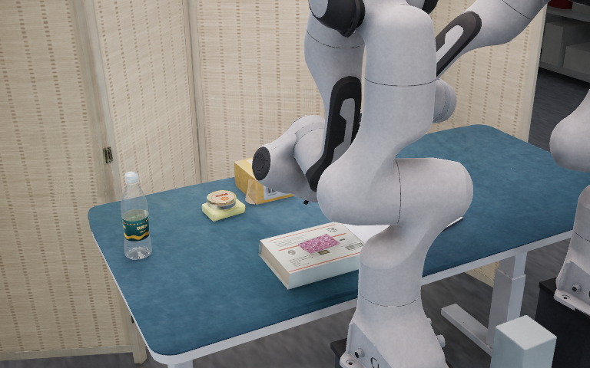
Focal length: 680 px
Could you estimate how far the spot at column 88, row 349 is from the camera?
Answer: 7.6ft
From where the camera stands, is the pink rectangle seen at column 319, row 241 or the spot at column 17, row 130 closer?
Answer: the pink rectangle seen at column 319, row 241
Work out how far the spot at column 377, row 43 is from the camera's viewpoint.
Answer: 3.3ft
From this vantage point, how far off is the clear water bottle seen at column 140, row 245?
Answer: 5.2ft
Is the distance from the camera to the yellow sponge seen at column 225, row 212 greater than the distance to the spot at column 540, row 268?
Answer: no
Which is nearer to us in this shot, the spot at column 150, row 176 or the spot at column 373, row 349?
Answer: the spot at column 373, row 349
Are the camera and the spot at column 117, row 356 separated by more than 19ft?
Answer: no
